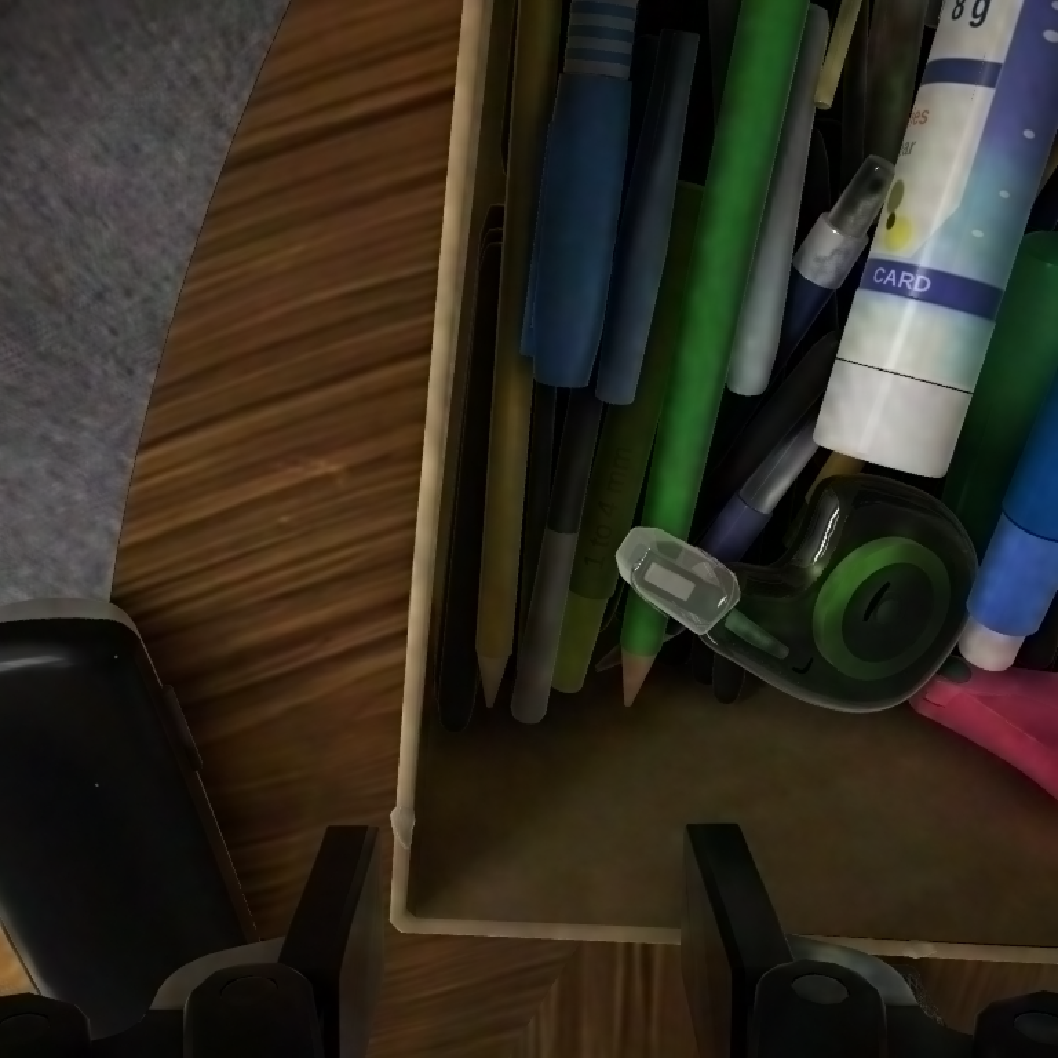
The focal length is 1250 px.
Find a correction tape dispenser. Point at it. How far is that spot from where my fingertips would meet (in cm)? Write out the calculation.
Where the fingertips would meet: at (533, 891), depth ≈ 16.4 cm
Correction tape dispenser: at (872, 546), depth ≈ 24.6 cm
Forward = object depth − fingertip depth = 24.6 − 16.4 = 8.2 cm
Right of the fingertips ≈ 6.7 cm
Down from the fingertips ≈ -4.4 cm
Total distance = √(forward² + right² + down²) = √(8.2² + 6.7² + (-4.4)²) = 11.5 cm
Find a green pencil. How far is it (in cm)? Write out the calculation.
Position in the image: (761, 75)
Opposite edges: (690, 259), (749, 271)
Apparent span = √((749 − 690)² + (271 − 259)²) = 60 px
Real span ≈ 1.0 cm
Distance = focal length × real span / apparent span = 1250 × 1.0 / 60 = 20.8 cm
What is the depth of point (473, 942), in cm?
37.0
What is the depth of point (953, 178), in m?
0.199
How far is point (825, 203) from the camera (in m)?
0.221
